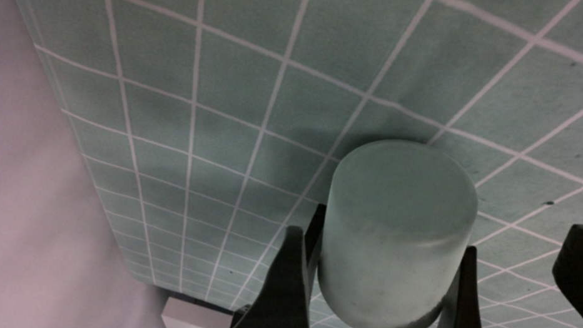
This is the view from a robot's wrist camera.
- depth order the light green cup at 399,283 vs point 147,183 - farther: Point 147,183
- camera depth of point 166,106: 7.3 in
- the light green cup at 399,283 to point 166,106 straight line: 5.9 in
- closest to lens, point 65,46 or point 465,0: Point 465,0
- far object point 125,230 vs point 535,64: Point 125,230
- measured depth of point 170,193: 10.4 in
